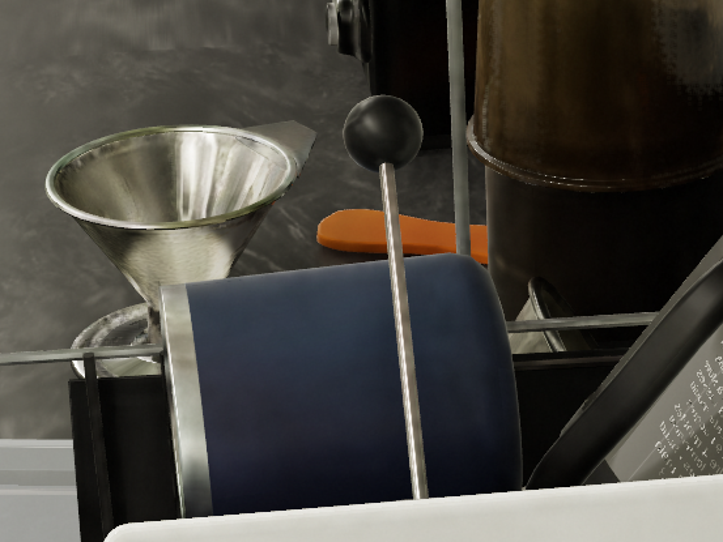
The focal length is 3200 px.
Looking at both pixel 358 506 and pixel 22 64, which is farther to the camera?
pixel 22 64

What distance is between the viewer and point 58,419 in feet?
4.35

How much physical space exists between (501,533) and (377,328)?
17.4 centimetres

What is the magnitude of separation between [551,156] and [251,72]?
0.45 meters

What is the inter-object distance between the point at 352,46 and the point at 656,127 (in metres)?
0.36

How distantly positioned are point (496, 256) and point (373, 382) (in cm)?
37.7

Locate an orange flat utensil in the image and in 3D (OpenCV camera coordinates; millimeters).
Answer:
(366, 235), at (2, -16, 1463)

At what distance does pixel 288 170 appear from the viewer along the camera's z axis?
133.8cm

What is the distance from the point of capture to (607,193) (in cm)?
124.1

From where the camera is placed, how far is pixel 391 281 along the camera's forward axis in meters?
0.90

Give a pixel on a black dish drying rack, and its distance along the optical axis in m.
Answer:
[120,469], 1.026 m

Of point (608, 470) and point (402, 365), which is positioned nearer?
point (402, 365)

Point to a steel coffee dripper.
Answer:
(160,178)

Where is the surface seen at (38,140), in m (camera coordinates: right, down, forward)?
(-0.161, -0.065, 1.596)

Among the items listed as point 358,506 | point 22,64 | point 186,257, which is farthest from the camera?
point 22,64

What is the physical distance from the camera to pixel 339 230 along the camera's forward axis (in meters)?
1.47

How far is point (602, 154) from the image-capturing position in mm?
1230

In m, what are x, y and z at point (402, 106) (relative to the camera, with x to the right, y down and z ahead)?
(0.012, -0.047, 0.918)

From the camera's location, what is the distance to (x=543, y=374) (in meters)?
1.02

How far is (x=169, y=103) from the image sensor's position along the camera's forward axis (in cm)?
163.2
